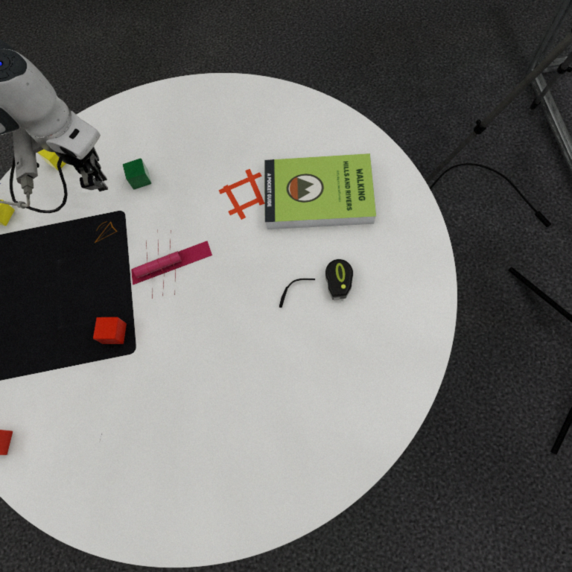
Between the red cube at (109, 326) and the tripod at (556, 53), which is at greater depth?
Answer: The tripod
What is the depth value of the magenta rolled strip at (159, 267)? No need to be exact.
Answer: 1.1 m
how far apart the black tape measure at (337, 275) and the tripod at (556, 53)
No need to be exact.
Answer: 1.0 m
Compare the surface at (481, 144) with the surface at (279, 83): which one is closer to the camera?
Answer: The surface at (279, 83)
